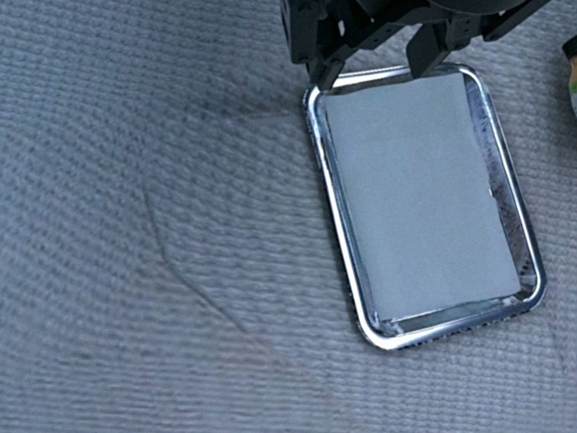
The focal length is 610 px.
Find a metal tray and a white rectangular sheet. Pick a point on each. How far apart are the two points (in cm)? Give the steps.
Metal tray: pixel (530, 256), depth ≈ 57.1 cm
White rectangular sheet: pixel (397, 184), depth ≈ 57.3 cm
Difference in the image plane ≈ 14.2 cm
Depth difference = 57.3 − 57.1 = 0.2 cm
Distance = √(difference in the image plane² + depth difference²) = √(14.2² + 0.2²) = 14.2 cm
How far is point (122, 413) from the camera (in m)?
0.488
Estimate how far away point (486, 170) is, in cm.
59.1
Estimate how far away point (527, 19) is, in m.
0.646
